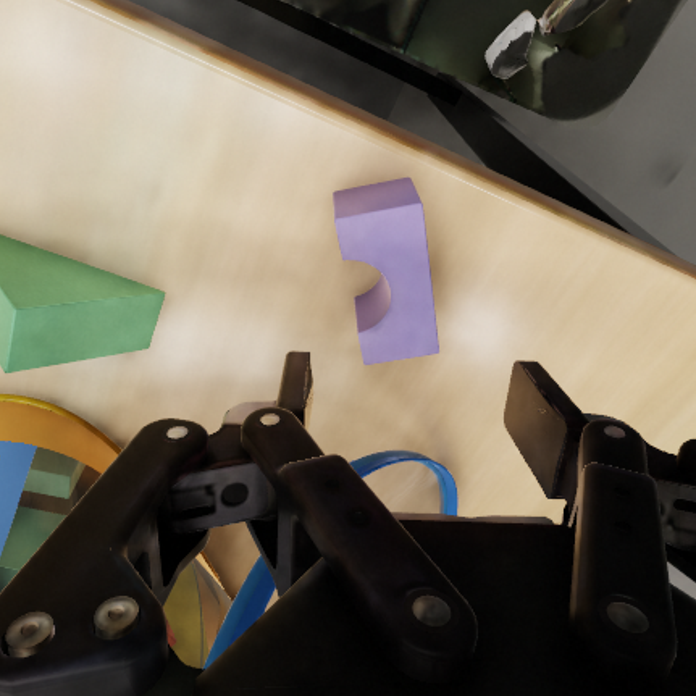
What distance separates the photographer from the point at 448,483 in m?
0.353

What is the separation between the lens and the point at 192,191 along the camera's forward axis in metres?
0.260

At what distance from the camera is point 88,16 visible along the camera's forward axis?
22.0cm

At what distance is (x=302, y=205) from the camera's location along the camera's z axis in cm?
26.5

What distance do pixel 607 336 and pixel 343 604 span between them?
0.905 feet

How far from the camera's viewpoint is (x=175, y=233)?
27.1cm

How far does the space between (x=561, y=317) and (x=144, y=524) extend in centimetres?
26.2

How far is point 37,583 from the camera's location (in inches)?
2.96

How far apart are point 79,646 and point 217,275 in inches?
9.08

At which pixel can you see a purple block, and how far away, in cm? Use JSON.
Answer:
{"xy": [396, 231], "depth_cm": 23.4}

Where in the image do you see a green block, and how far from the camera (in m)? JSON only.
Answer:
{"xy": [78, 302], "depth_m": 0.252}

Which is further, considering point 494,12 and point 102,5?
point 494,12

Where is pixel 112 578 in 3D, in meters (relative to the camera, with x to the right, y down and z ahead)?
(-0.033, 0.032, 0.077)

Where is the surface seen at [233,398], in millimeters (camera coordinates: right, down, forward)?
(-67, 29, 327)

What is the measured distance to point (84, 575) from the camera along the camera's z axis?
7.7 centimetres

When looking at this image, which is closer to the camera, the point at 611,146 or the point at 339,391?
the point at 339,391

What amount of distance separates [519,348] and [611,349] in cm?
5.1

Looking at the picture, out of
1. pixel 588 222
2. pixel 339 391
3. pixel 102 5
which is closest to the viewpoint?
pixel 102 5

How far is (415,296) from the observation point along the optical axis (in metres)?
0.251
